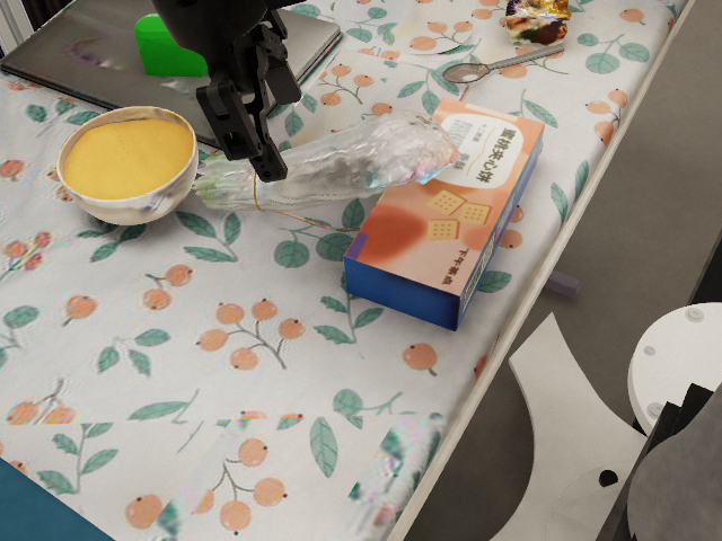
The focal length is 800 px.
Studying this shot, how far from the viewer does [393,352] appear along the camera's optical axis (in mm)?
601

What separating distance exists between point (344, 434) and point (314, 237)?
0.188m

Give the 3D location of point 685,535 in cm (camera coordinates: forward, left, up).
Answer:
(45.0, -18.1, -14.9)

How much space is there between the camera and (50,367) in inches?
23.76

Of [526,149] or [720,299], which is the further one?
[720,299]

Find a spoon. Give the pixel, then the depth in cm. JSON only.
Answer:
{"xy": [454, 77], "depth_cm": 80.0}

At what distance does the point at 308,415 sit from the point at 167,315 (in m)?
0.148

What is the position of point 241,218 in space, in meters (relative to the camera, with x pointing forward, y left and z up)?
(0.694, 0.104, 0.046)

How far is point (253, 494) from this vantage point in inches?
21.01

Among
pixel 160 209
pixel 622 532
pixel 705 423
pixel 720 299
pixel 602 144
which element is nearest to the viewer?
pixel 705 423

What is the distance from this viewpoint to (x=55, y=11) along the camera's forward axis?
1.082 meters

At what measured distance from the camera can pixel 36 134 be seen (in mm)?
777

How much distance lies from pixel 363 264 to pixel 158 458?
0.203 m

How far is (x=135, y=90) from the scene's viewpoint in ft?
2.603

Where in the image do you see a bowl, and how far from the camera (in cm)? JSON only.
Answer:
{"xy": [142, 204], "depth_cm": 64.3}

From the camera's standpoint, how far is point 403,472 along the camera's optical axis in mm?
540

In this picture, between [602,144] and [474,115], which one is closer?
[474,115]

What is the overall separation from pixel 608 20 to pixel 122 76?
0.514m

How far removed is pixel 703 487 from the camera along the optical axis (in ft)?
1.403
